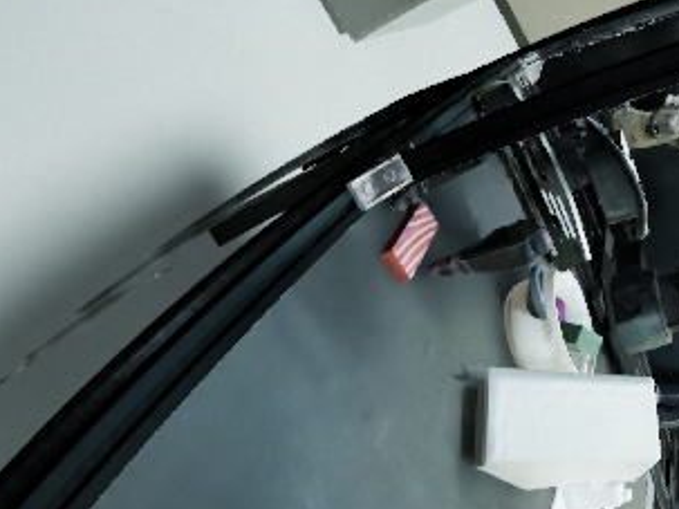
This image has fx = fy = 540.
Operator: Can you tell me whether the point at (238, 355) or the white knife block at pixel (606, 413) is closer to the camera?
[a] the white knife block at pixel (606, 413)
[b] the point at (238, 355)
Robot: [b] the point at (238, 355)
Operator: Work out how far the point at (323, 292) is from the camera's viewpoint.
[a] 0.318 m
[b] 1.067 m
[c] 0.583 m
Robot: [a] 0.318 m
Operator: Check: the point at (415, 498) nearer than 0.2 m to camera?
[a] Yes
[b] No
Robot: [b] No
Operator: How far does the point at (563, 198) lie from the point of view of this shot?
[a] 0.056 m
[b] 0.195 m
[c] 0.104 m
[d] 0.365 m
Robot: [d] 0.365 m
